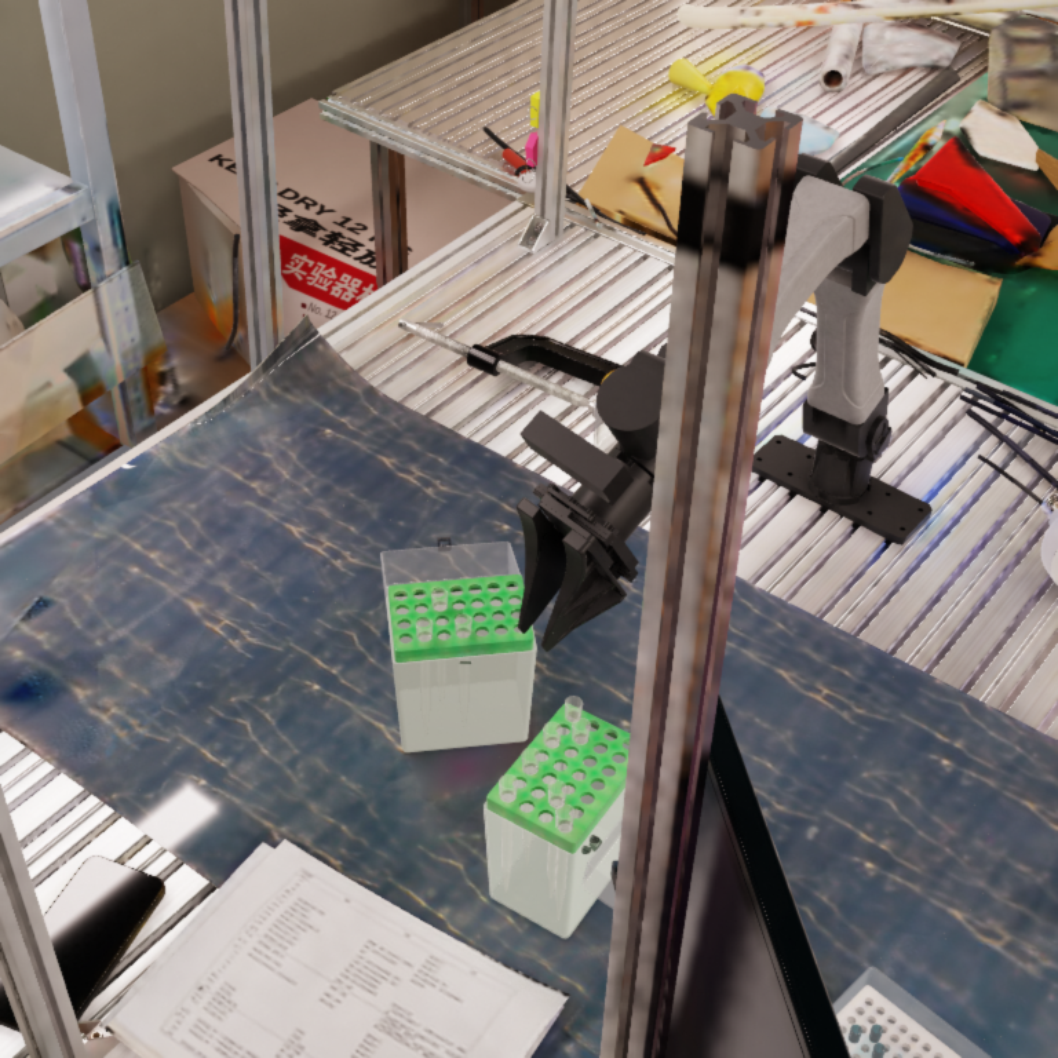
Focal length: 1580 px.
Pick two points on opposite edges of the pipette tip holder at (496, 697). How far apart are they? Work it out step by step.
Physical span ~ 20.2 cm
Edges: (451, 542), (474, 746)
Apparent span = sqrt((474 - 451)**2 + (746 - 542)**2) = 205 px
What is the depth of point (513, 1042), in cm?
122.2
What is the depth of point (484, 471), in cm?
174.9
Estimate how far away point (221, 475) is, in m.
1.733
